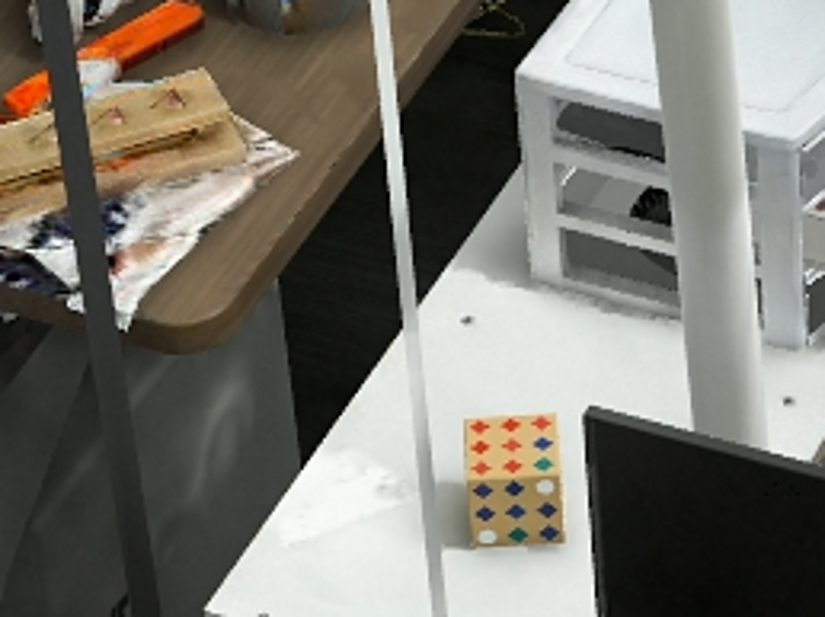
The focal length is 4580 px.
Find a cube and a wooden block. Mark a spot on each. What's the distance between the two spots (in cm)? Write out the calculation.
Cube: pixel (506, 461), depth ≈ 282.4 cm
Wooden block: pixel (183, 116), depth ≈ 328.4 cm
Difference in the image plane ≈ 28.3 cm
Depth difference = 328.4 - 282.4 = 46.0 cm
Straight-line distance = √(difference in the image plane² + depth difference²) = √(28.3² + 46.0²) = 54.0 cm
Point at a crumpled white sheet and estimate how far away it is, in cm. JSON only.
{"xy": [161, 225], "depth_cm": 325.7}
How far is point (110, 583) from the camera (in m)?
3.72
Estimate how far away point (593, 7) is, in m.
2.98
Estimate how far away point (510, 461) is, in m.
2.82
